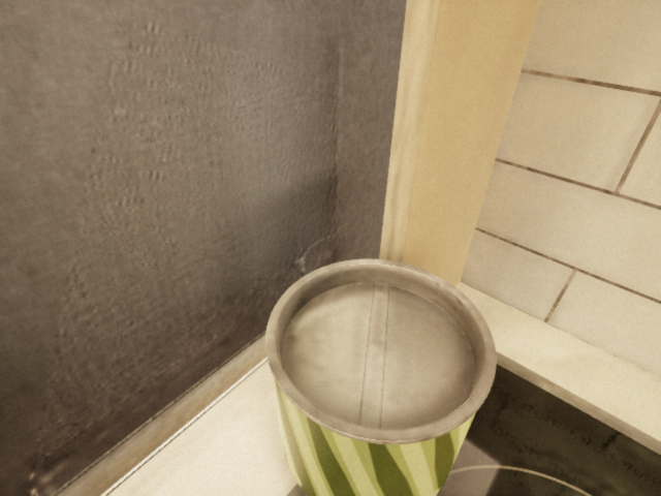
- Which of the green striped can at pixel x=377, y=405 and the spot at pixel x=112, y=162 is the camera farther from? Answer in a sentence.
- The spot at pixel x=112, y=162 sits farther back.
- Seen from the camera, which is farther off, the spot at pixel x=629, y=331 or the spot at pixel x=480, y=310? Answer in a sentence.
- The spot at pixel x=480, y=310 is farther.
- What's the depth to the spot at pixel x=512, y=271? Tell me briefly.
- Roughly 196 millimetres.
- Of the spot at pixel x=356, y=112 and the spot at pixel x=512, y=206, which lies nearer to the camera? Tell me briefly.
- The spot at pixel x=512, y=206, I think.
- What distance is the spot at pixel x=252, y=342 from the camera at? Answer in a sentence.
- It's roughly 163 millimetres from the lens.
